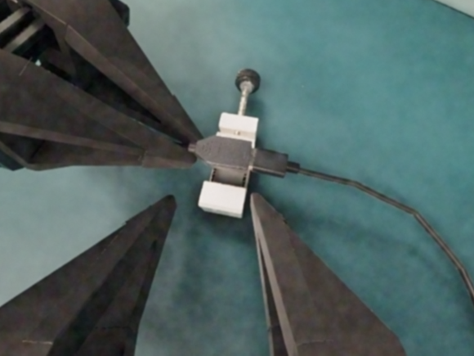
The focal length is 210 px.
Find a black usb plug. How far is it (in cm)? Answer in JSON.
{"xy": [272, 158], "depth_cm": 11.4}
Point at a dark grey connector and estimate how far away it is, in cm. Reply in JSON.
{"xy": [207, 153], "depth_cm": 11.3}
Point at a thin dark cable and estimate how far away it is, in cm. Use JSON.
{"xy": [440, 242], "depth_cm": 11.1}
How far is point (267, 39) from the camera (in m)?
0.198
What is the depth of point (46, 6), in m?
0.078
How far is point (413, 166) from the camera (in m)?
0.150
